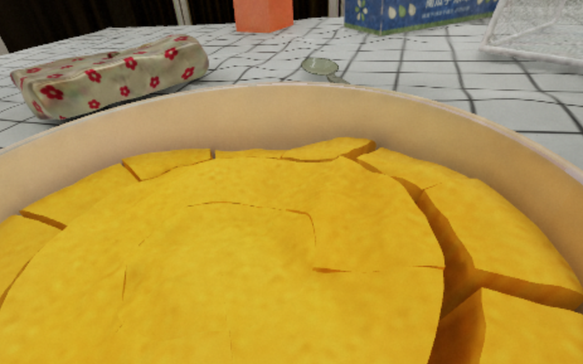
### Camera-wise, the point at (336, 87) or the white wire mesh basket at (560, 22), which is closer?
the point at (336, 87)

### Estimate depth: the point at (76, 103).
about 23.4 centimeters

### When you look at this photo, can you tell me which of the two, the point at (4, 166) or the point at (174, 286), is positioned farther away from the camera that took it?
the point at (4, 166)

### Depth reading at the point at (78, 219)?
about 6.9 centimeters

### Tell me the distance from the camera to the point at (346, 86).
about 8.8 centimeters

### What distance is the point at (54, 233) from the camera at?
about 6.8 centimeters

